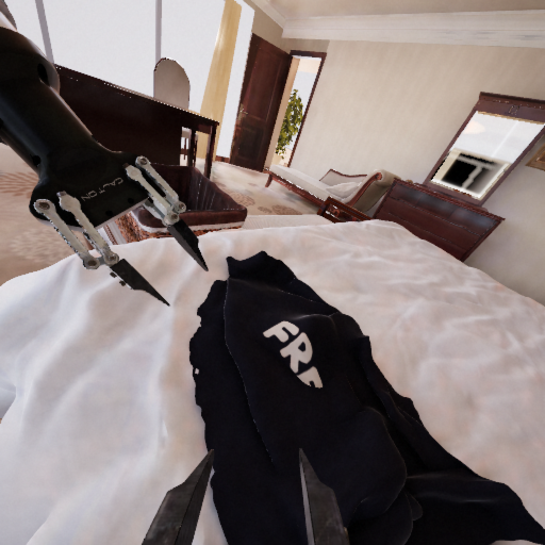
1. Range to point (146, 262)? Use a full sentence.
From the lens, point (146, 262) is about 36.5 centimeters away.
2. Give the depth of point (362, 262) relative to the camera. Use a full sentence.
Seen from the camera, point (362, 262) lies at a depth of 71.6 centimeters.
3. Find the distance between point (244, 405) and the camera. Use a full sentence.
Looking through the camera, point (244, 405) is about 26.1 centimeters away.
